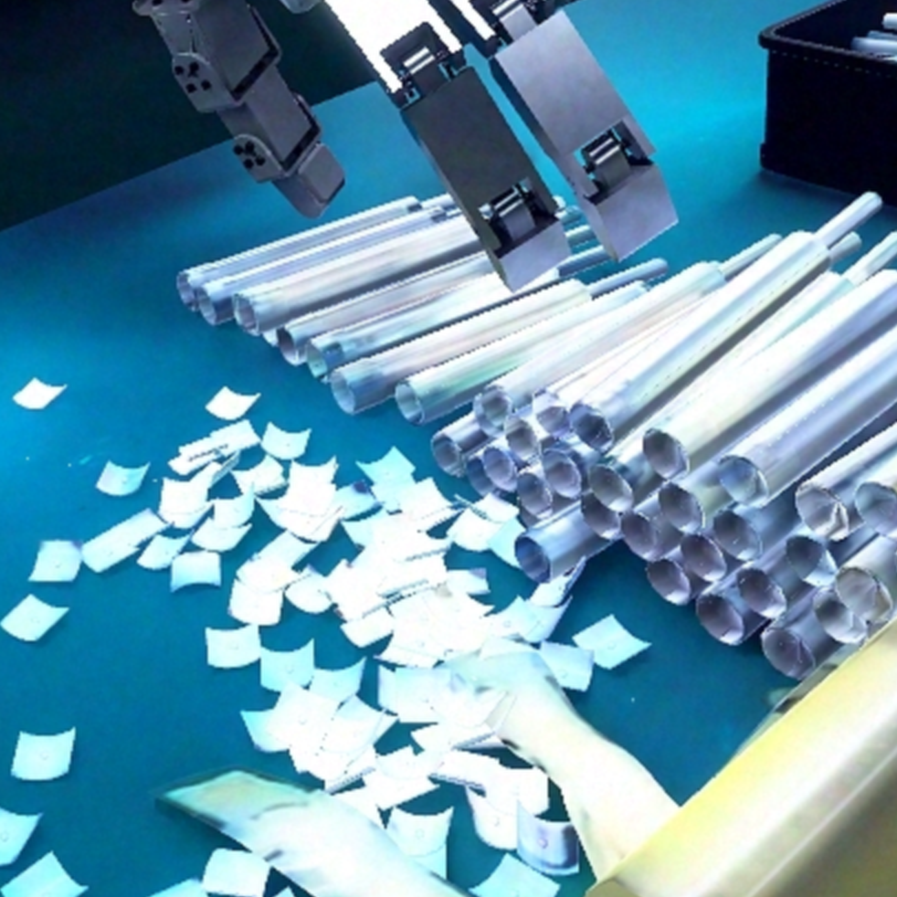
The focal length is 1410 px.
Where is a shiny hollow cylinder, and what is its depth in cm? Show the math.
Position in the image: (562, 535)
Edges: (519, 567), (588, 526)
Apparent size = sqrt((588 - 519)**2 + (567 - 526)**2) = 80 px
Actual size ~ 2.3 cm
Depth = focal length * actual size / apparent size = 1410 * 2.3 / 80 = 40.5 cm
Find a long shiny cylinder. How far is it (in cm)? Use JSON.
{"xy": [374, 270], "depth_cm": 53.6}
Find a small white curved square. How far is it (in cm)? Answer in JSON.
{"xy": [237, 871], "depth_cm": 31.9}
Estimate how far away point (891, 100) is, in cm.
57.2
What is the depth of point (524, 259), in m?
0.445
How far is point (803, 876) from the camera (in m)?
0.208
